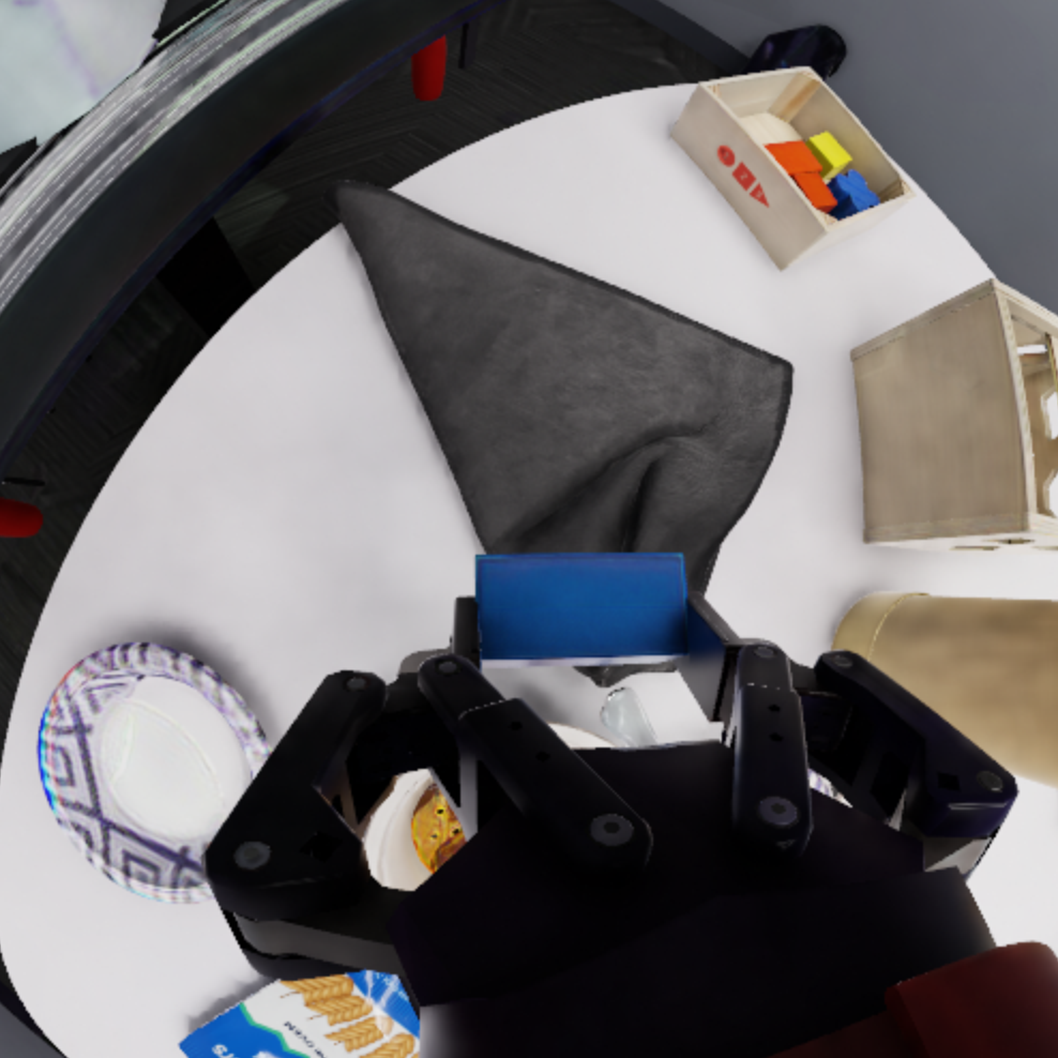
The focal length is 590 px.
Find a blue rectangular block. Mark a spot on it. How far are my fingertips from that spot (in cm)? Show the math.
Where the fingertips would meet: pixel (575, 615), depth ≈ 17.2 cm
Blue rectangular block: pixel (647, 624), depth ≈ 15.5 cm
Forward = object depth - fingertip depth = 15.5 - 17.2 = -1.7 cm
Right of the fingertips ≈ 1.7 cm
Down from the fingertips ≈ 0.2 cm
Straight-line distance = √(forward² + right² + down²) = √((-1.7)² + 1.7² + 0.2²) = 2.4 cm
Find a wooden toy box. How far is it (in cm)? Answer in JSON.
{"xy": [973, 448], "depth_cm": 23.2}
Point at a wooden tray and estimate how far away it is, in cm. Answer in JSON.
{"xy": [744, 170], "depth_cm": 29.0}
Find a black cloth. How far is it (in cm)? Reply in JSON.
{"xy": [583, 412], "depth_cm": 31.5}
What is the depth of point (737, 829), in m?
0.073
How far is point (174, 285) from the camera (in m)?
0.388
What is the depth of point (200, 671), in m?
0.279
